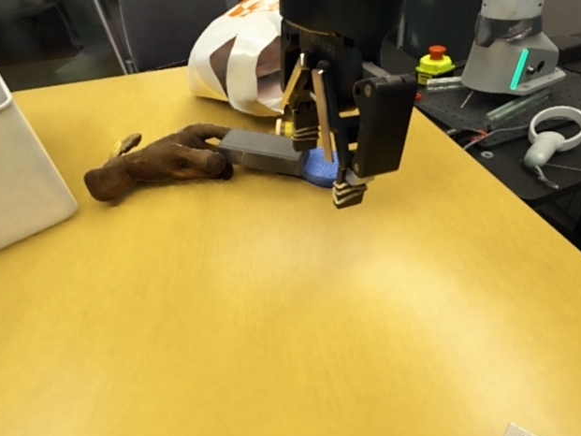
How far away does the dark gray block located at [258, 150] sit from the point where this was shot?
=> 48.5 cm
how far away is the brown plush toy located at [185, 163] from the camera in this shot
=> 52.3 cm
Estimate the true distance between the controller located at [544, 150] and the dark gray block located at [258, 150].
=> 49.2 cm
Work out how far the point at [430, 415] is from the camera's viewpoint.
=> 26.0 cm
